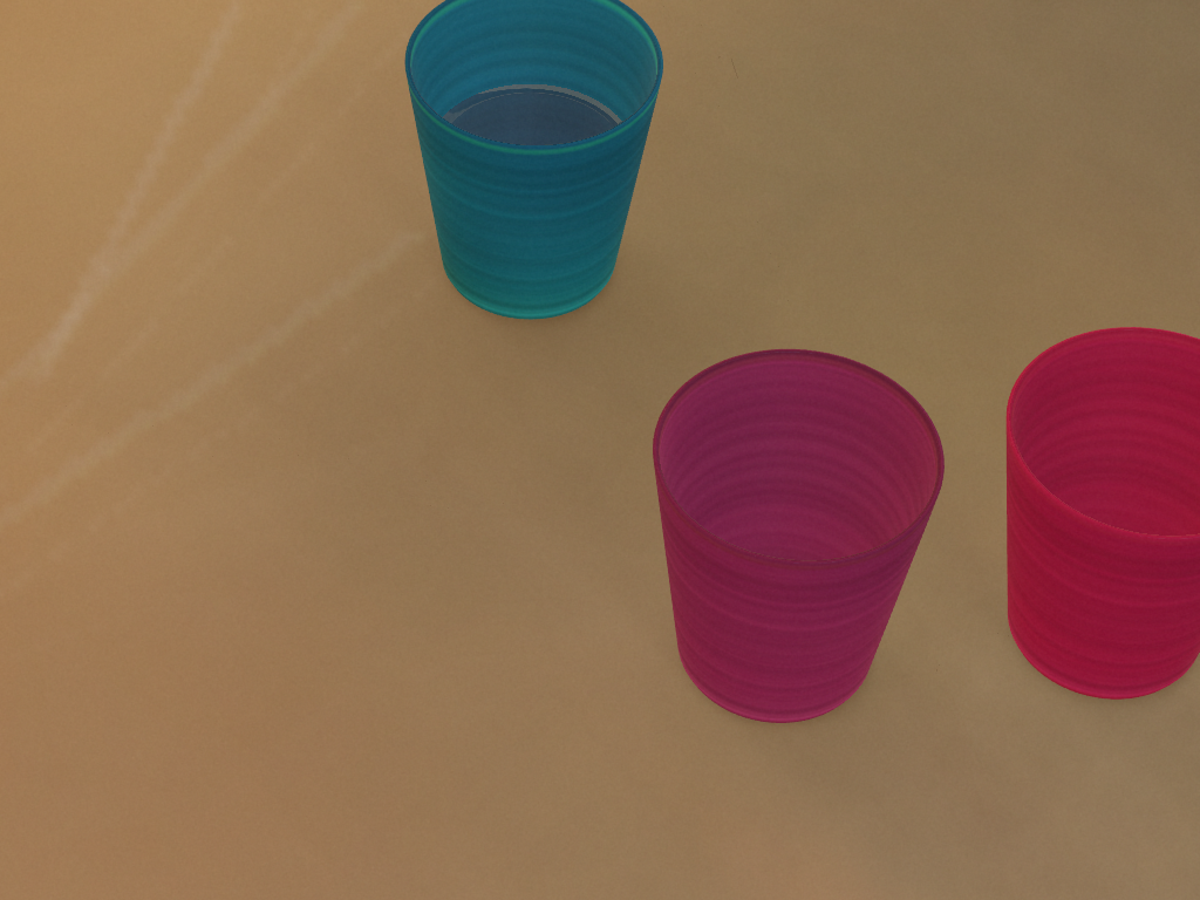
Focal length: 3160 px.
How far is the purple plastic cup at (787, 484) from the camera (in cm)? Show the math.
Actual size ≈ 10.0 cm
Opposite edges: (704, 694), (839, 355)
Apparent size = √((839 - 704)² + (694 - 355)²) = 365 px
Distance from the camera = focal length × actual size / apparent size = 3160 × 10.0 / 365 = 86.6 cm
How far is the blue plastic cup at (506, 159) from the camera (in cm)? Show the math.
Actual size ≈ 6.4 cm
Opposite edges: (423, 159), (641, 159)
Apparent size = 641 - 423 = 218 px
Distance from the camera = focal length × actual size / apparent size = 3160 × 6.4 / 218 = 92.8 cm
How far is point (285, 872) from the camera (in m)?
0.833
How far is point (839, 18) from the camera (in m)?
1.064
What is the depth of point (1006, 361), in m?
0.957
